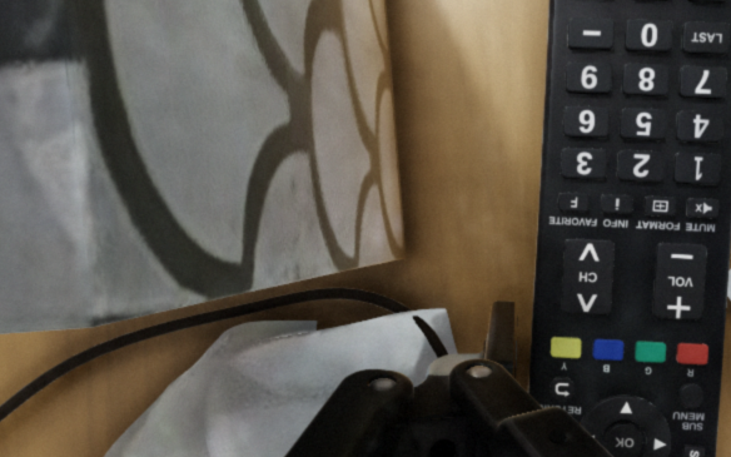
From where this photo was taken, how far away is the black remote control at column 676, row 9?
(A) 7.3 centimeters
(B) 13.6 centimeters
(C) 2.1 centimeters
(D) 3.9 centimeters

B

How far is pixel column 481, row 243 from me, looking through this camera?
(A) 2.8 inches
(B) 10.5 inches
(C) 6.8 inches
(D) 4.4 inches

C

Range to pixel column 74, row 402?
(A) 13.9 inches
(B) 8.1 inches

B

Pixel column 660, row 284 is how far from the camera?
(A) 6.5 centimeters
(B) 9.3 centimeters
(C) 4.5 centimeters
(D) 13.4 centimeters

D

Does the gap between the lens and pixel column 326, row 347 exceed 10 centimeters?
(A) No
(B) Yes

B

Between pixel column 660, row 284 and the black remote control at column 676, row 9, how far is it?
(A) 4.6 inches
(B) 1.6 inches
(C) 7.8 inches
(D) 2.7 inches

D

